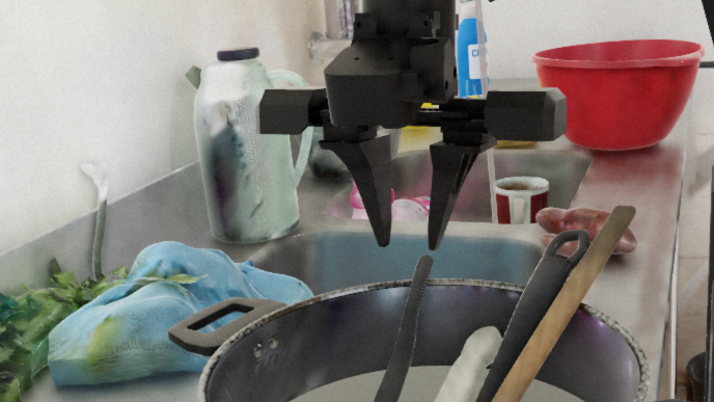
Question: For this image, determine the depth of the wooden spoon at (576, 280). Measure in millimetres.
Answer: 547mm

Question: Find the depth of the red plastic bowl at (619, 92). Measure in millimetres.
Answer: 1304mm

Question: How far would I have to move to get from the tall green container at (257, 209) to the wooden spoon at (576, 280) in a straight line in millimetres?
Answer: 588mm

Question: Given the dark serving spoon at (403, 343) and the tall green container at (257, 209), return the one closer to the camera.
Answer: the dark serving spoon

Question: Checking: how far is the dark serving spoon at (403, 343) from the red plastic bowl at (619, 92) in millimetres?
Answer: 862mm

Question: Find the depth of the white handled knife at (471, 374). Measure in millimetres.
Answer: 543mm

Question: Is the point at (393, 83) more in the foreground than the point at (254, 101)? Answer yes or no.
Answer: yes

Question: farther from camera: the point at (312, 61) than the point at (179, 234)? Answer yes or no.
Answer: yes

